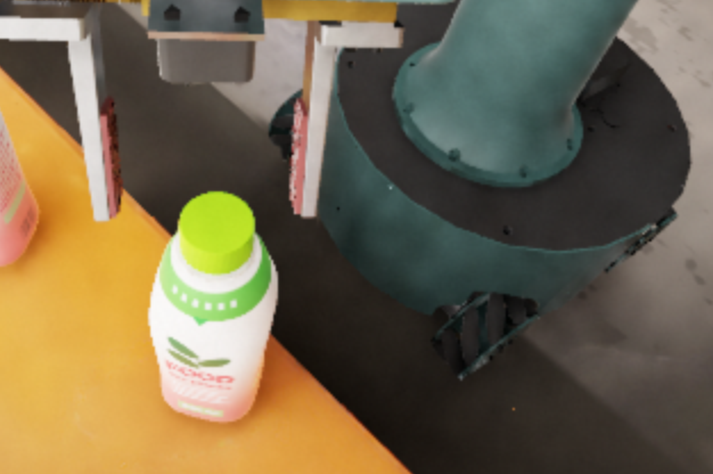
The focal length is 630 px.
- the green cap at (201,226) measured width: 3.0 cm
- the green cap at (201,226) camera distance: 24.9 cm
